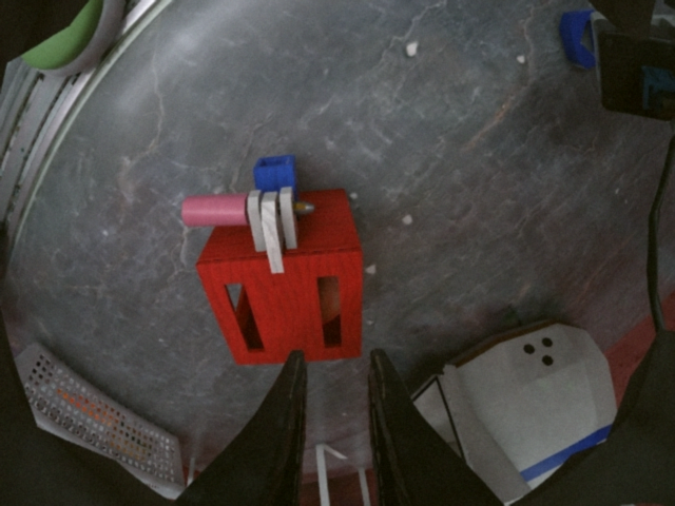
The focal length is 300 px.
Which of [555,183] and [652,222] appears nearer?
[652,222]

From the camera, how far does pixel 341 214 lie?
16.2 centimetres

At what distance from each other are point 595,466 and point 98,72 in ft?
0.812

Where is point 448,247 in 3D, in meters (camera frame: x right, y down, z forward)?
(0.087, -0.005, 0.227)

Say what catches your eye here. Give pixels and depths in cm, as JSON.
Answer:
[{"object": "pink cylinder", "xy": [213, 208], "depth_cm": 12.5}, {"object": "red crate", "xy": [264, 310], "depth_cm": 14.6}, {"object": "white plastic basket", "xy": [156, 480], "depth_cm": 27.4}]

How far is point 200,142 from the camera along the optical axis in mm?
167

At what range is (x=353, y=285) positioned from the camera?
0.142 metres

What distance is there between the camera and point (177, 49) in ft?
0.434

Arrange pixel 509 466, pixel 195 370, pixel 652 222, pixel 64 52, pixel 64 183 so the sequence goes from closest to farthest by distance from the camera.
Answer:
pixel 652 222 < pixel 64 52 < pixel 64 183 < pixel 509 466 < pixel 195 370

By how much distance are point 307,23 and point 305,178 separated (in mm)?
96

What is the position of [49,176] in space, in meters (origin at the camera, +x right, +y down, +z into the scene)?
(-0.228, -0.060, 0.157)

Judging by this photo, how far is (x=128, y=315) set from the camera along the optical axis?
0.241 metres

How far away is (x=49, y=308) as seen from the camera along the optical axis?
0.229 meters

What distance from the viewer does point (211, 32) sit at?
0.427 feet

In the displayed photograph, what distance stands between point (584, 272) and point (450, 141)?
0.242 m

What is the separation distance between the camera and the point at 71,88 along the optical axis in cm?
13.2

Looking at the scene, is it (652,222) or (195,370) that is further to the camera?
(195,370)

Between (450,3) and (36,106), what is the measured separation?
0.294m
